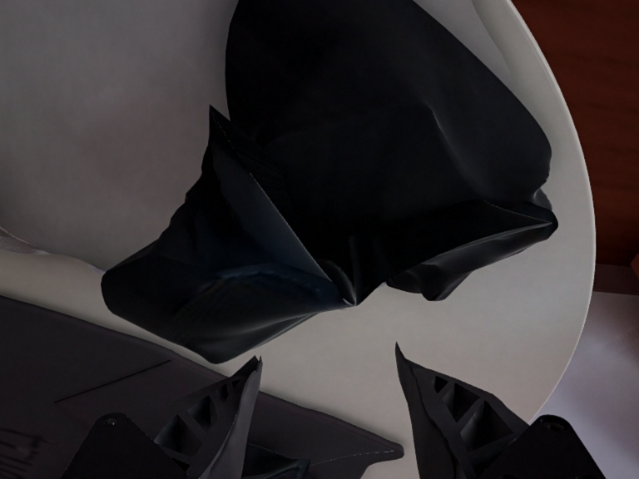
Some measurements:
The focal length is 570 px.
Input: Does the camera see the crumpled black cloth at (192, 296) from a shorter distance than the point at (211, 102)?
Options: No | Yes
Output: Yes
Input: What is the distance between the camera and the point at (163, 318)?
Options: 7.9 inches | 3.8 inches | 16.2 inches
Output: 7.9 inches
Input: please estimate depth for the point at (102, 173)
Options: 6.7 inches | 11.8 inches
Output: 11.8 inches
